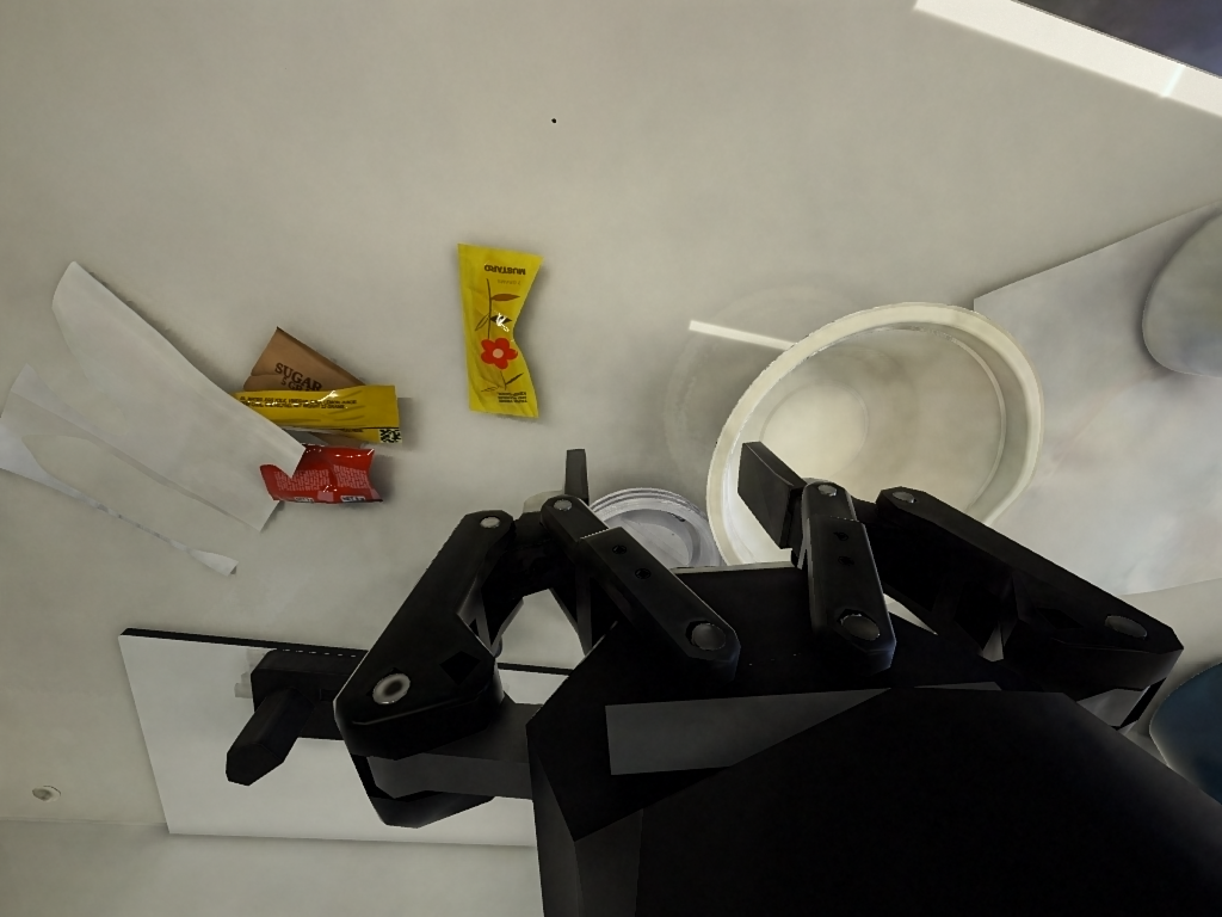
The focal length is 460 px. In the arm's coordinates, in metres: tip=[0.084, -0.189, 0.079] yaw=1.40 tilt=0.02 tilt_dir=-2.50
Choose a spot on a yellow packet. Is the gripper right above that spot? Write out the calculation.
Yellow packet: pixel (513, 275)
Spot straight below the gripper: (635, 402)
Error right in the picture ≈ -0.058 m
Error up in the picture ≈ 0.063 m
Picture right, in the arm's axes = (cos(yaw), sin(yaw)) = (cos(1.40), sin(1.40)) = (0.170, 0.985)
Picture up, in the arm's axes = (-sin(yaw), cos(yaw)) = (-0.985, 0.170)
Move = error right * picture right + error up * picture up = -0.058 * (0.170, 0.985) + 0.063 * (-0.985, 0.170) = (-0.072, -0.046) m
Goal = tip + move = (0.084, -0.189) + (-0.072, -0.046) = (0.012, -0.235) m
Length of the move = sqrt((-0.072)^2 + (-0.046)^2) = 0.085 m
Lined up (within 0.02 m)? 0.085 >= 0.02, so no
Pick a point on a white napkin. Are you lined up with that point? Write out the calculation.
White napkin: pixel (142, 376)
Spot straight below the gripper: (635, 402)
Error right in the picture ≈ -0.233 m
Error up in the picture ≈ 0.022 m
Picture right, in the arm's axes = (cos(yaw), sin(yaw)) = (cos(1.40), sin(1.40)) = (0.170, 0.985)
Picture up, in the arm's axes = (-sin(yaw), cos(yaw)) = (-0.985, 0.170)
Move = error right * picture right + error up * picture up = -0.233 * (0.170, 0.985) + 0.022 * (-0.985, 0.170) = (-0.061, -0.226) m
Goal = tip + move = (0.084, -0.189) + (-0.061, -0.226) = (0.023, -0.415) m
Length of the move = sqrt((-0.061)^2 + (-0.226)^2) = 0.234 m
Lined up (within 0.02 m)? 0.234 >= 0.02, so no
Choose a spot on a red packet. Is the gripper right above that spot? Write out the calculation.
Red packet: pixel (334, 467)
Spot straight below the gripper: (635, 402)
Error right in the picture ≈ -0.153 m
Error up in the picture ≈ -0.024 m
Picture right, in the arm's axes = (cos(yaw), sin(yaw)) = (cos(1.40), sin(1.40)) = (0.170, 0.985)
Picture up, in the arm's axes = (-sin(yaw), cos(yaw)) = (-0.985, 0.170)
Move = error right * picture right + error up * picture up = -0.153 * (0.170, 0.985) + (-0.024) * (-0.985, 0.170) = (-0.002, -0.155) m
Goal = tip + move = (0.084, -0.189) + (-0.002, -0.155) = (0.082, -0.344) m
Length of the move = sqrt((-0.002)^2 + (-0.155)^2) = 0.155 m
Lined up (within 0.02 m)? 0.155 >= 0.02, so no
